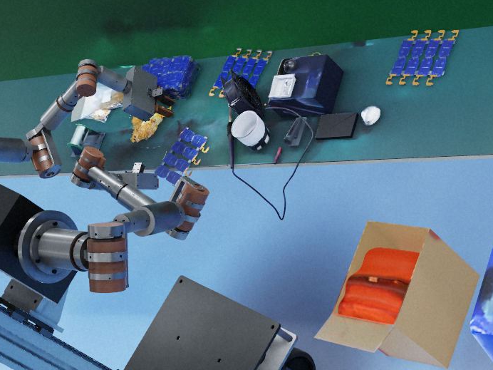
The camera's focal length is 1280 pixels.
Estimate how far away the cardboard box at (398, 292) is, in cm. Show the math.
True size ≈ 38.1 cm
Endpoints: (346, 274), (466, 315)
Size in pixels = √((466 − 346)² + (315 − 274)²) = 127 px
Distance from the camera = focal length × true size / size in pixels = 1280 × 38.1 / 127 = 384.0 cm
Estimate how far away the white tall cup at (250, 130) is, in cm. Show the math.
True size ≈ 10.9 cm
Endpoints: (237, 117), (265, 145)
Size in pixels = √((265 − 237)² + (145 − 117)²) = 40 px
Distance from the camera = focal length × true size / size in pixels = 1280 × 10.9 / 40 = 348.8 cm
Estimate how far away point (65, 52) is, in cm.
429.6
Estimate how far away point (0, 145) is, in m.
3.651
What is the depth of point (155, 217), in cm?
306.4
